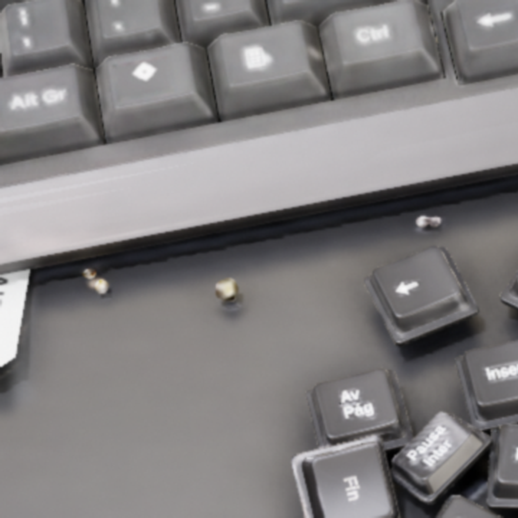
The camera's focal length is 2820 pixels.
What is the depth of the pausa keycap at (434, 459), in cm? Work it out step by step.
Actual size ≈ 1.8 cm
Endpoints: (404, 490), (470, 424)
Apparent size = √((470 − 404)² + (490 − 424)²) = 93 px
Depth = focal length × actual size ÷ apparent size = 2820 × 1.8 ÷ 93 = 54.6 cm
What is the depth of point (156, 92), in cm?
57.0
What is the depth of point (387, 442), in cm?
53.7
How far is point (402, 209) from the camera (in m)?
0.58
